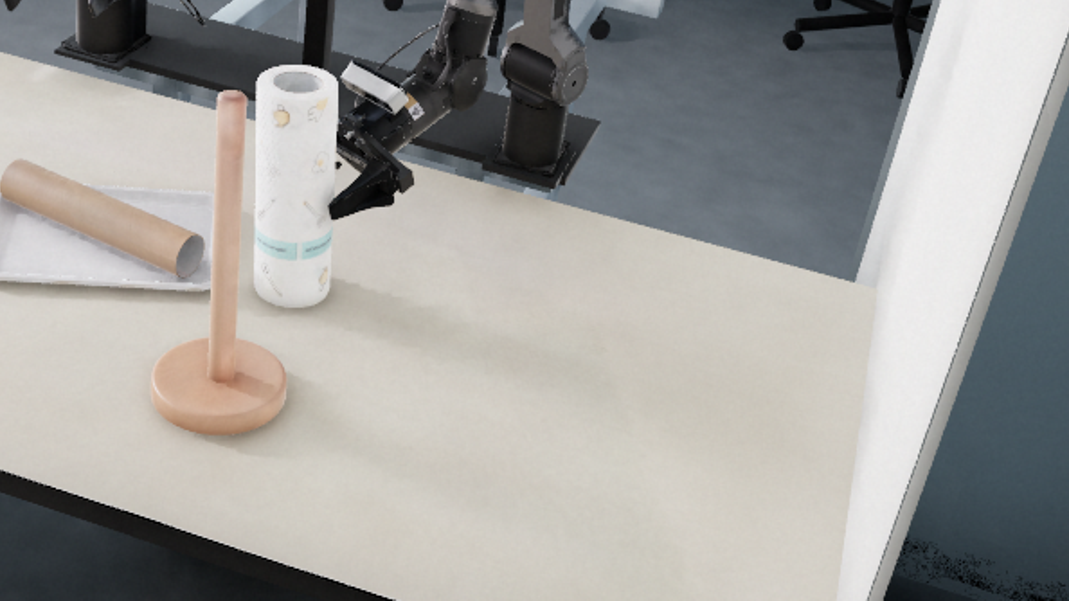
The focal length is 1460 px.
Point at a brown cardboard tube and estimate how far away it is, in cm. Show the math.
Position in the image: (18, 179)
Opposite edges: (3, 173), (201, 261)
Size in pixels = sqrt((201 - 3)**2 + (261 - 173)**2) = 217 px
Physical size ~ 24.7 cm
Distance = focal length * physical size / size in pixels = 1460 * 24.7 / 217 = 166.2 cm
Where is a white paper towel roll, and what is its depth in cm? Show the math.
Position in the image: (281, 117)
Opposite edges: (294, 307), (297, 64)
Size in pixels = sqrt((297 - 294)**2 + (307 - 64)**2) = 243 px
Physical size ~ 25.7 cm
Distance = focal length * physical size / size in pixels = 1460 * 25.7 / 243 = 154.4 cm
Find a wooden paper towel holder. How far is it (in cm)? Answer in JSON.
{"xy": [245, 371], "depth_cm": 140.6}
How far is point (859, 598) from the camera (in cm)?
111.5
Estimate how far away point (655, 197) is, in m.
3.389
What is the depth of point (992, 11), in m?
1.267
